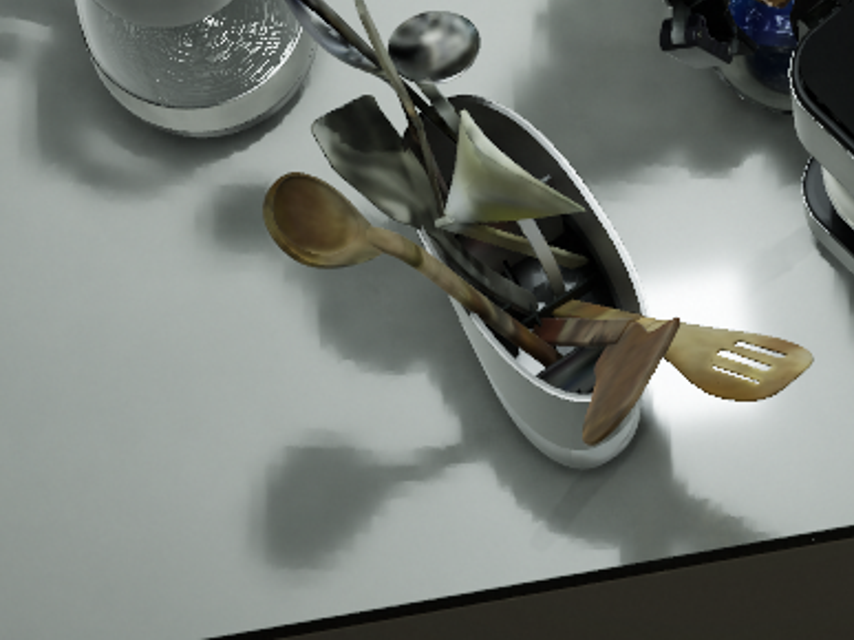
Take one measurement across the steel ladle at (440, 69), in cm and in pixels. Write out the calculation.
Real size ≈ 5.4 cm
Edge pixels: (419, 90), (478, 35)
Size in pixels = sqrt((478 - 419)^2 + (90 - 35)^2) = 81 px
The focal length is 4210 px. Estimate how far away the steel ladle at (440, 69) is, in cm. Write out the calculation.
Distance = focal length * real size / size in pixels = 4210 * 5.4 / 81 = 280.7 cm
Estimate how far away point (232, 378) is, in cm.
281.9
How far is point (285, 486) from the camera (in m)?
2.790
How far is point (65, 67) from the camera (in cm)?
290.6
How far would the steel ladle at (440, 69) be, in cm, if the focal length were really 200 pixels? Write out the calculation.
Distance = focal length * real size / size in pixels = 200 * 5.4 / 81 = 13.3 cm
